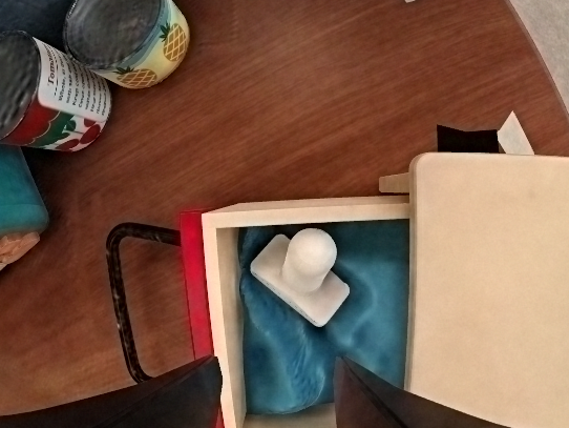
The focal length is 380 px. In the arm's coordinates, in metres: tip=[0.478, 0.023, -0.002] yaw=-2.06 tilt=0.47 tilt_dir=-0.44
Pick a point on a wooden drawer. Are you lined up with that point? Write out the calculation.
Wooden drawer: pixel (217, 330)
Spot straight below the gripper: (289, 291)
Error right in the image ≈ -0.028 m
Error up in the image ≈ -0.009 m
Image right, in the arm's axes = (cos(yaw), sin(yaw)) = (cos(-2.06), sin(-2.06)) = (-0.470, -0.883)
Image up, in the arm's axes = (-sin(yaw), cos(yaw)) = (0.883, -0.470)
Move = error right × image right + error up × image up = -0.028 × (-0.470, -0.883) + (-0.009) × (0.883, -0.470) = (0.005, 0.029) m
New position = tip + move = (0.478, 0.023) + (0.005, 0.029) = (0.483, 0.052) m
Length of the move = √(0.005² + 0.029²) = 0.029 m
Lined up (within 0.02 m)? 0.029 ≥ 0.02, so no
